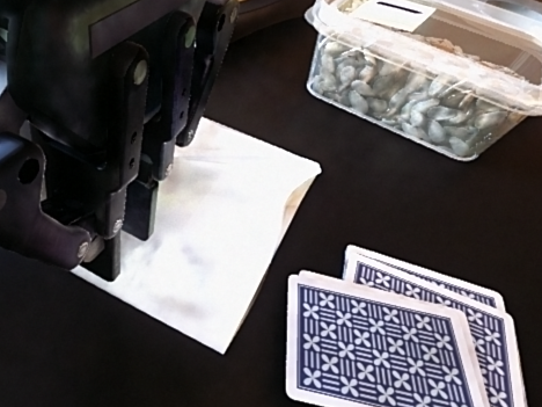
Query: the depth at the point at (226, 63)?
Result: 367 mm.
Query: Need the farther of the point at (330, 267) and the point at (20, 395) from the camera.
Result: The point at (330, 267).
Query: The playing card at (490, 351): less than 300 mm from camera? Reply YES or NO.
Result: YES.
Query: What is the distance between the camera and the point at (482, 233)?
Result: 296 mm.
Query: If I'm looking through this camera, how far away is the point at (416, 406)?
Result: 180 mm.
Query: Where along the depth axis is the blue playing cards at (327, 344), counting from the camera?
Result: 187 mm.
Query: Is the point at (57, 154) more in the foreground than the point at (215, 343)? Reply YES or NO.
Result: YES.
